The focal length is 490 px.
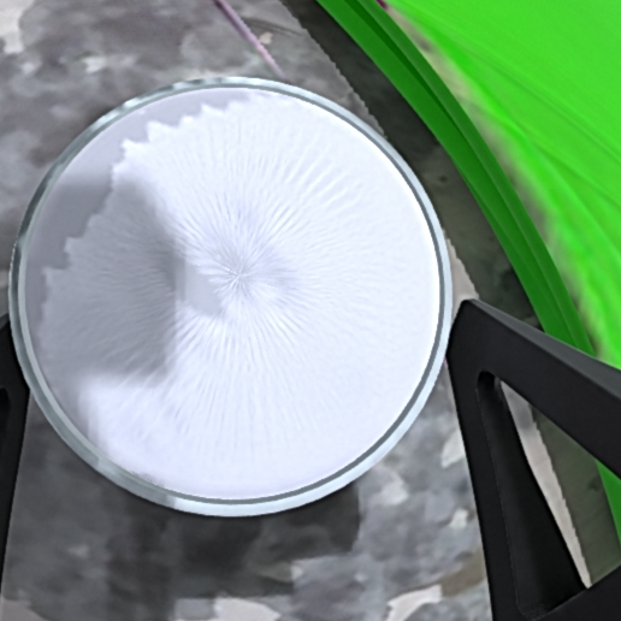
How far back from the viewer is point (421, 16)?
0.14 m

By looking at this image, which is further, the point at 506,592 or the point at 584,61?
the point at 584,61

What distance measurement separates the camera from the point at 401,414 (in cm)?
8.5

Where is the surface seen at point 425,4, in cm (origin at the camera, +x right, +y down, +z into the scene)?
(4.4, -10.1, 14.2)

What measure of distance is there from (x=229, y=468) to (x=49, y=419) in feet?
0.10

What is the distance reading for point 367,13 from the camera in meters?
0.15

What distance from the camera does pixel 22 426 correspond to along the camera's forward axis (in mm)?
82

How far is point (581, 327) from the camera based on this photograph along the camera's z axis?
0.14 meters

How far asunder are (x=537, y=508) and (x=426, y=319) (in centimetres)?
4.3

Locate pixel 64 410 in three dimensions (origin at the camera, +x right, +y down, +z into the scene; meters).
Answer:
(-0.038, 0.017, 0.070)

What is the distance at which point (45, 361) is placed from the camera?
0.227ft

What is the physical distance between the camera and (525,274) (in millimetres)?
172

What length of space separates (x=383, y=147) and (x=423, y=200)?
1.2cm

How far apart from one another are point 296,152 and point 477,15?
0.387ft

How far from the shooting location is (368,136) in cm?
8.9

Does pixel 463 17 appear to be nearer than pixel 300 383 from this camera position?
No

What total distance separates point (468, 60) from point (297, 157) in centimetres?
9.7

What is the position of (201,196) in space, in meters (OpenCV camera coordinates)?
(-0.018, -0.019, 0.077)

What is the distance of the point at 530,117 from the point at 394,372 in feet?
0.37

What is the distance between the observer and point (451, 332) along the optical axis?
0.335 feet

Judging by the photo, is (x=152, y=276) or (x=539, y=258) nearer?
(x=152, y=276)
